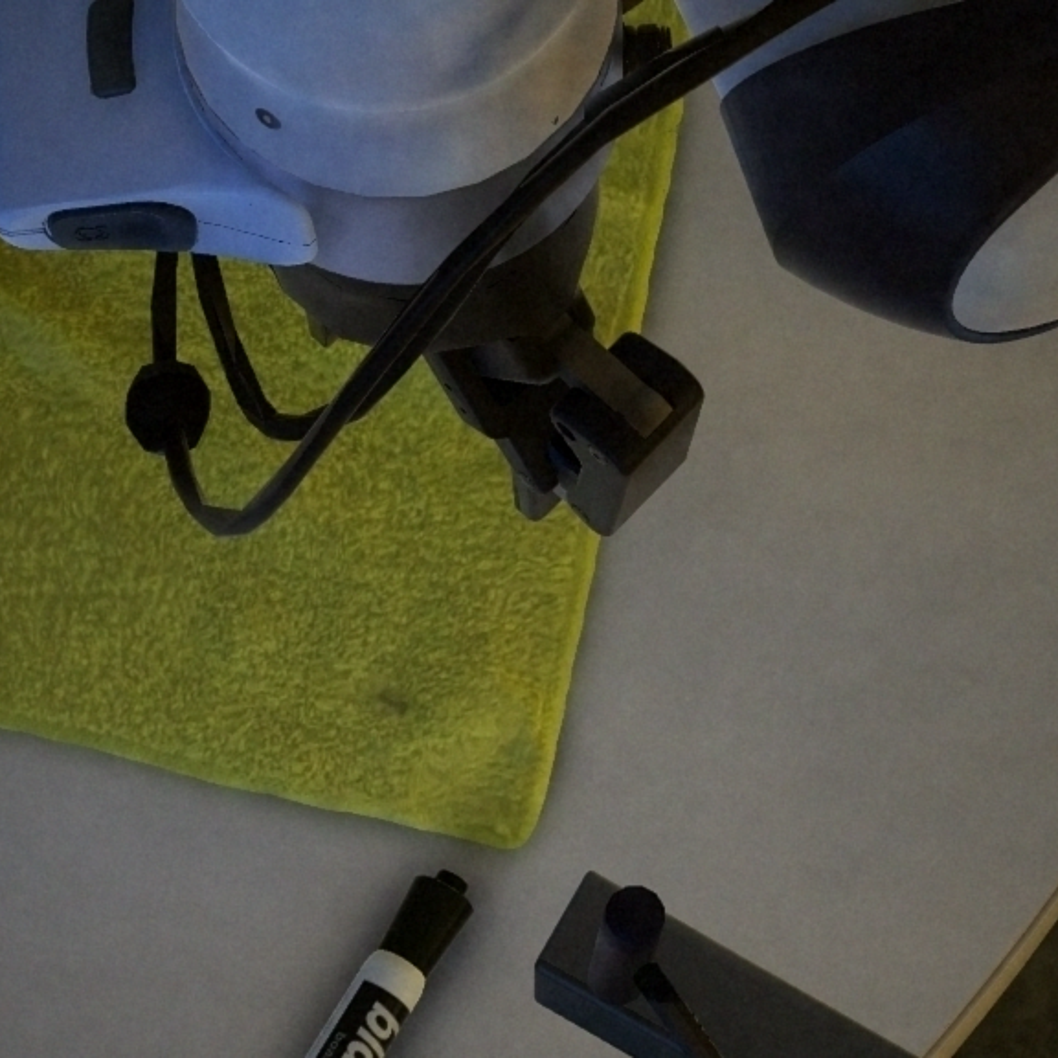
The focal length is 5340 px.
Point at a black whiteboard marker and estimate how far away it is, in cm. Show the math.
Pixel: (373, 1018)
Edge pixels: (341, 1000), (396, 1034)
Size in pixels = √((396 - 341)² + (1034 - 1000)²) = 65 px
Physical size ≈ 1.7 cm
Depth = focal length · physical size / size in pixels = 5340 · 1.7 / 65 = 139.7 cm
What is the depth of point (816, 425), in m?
1.475
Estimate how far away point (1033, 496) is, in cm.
146.9
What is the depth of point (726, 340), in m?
1.484
